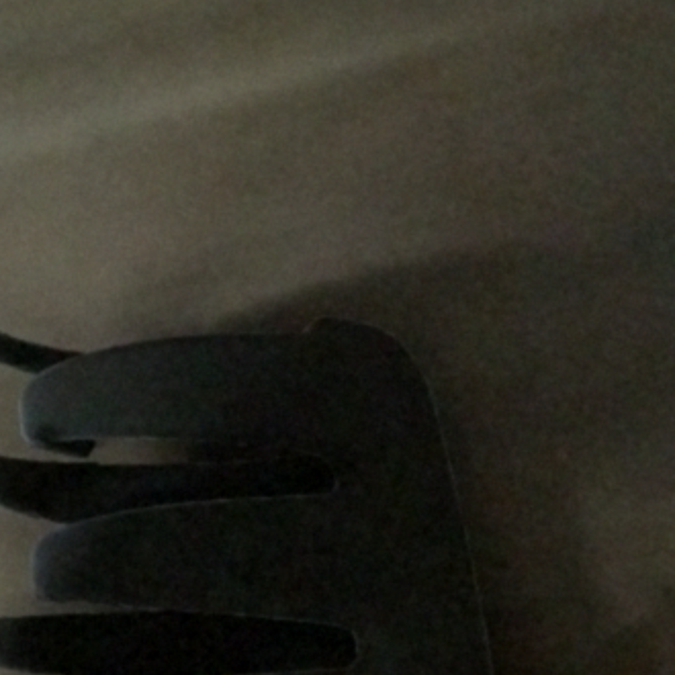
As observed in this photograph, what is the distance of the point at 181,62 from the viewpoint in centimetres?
14.8

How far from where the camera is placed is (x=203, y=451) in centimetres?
14.1

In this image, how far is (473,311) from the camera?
0.471 feet

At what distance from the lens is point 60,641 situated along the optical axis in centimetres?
12.1

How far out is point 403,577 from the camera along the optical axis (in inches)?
4.39

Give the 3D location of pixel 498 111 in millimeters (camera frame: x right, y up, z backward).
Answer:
(15, 21, -148)

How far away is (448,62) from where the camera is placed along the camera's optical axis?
0.149 metres

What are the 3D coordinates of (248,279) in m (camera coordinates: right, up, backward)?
(-0.008, 0.005, -0.144)

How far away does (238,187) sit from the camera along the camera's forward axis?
0.146 metres

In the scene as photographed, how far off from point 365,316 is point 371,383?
0.089 feet

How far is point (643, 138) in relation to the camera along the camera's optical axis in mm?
147

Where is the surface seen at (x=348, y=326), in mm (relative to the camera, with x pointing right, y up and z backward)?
(1, 1, -118)

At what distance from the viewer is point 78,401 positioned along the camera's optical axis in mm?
115
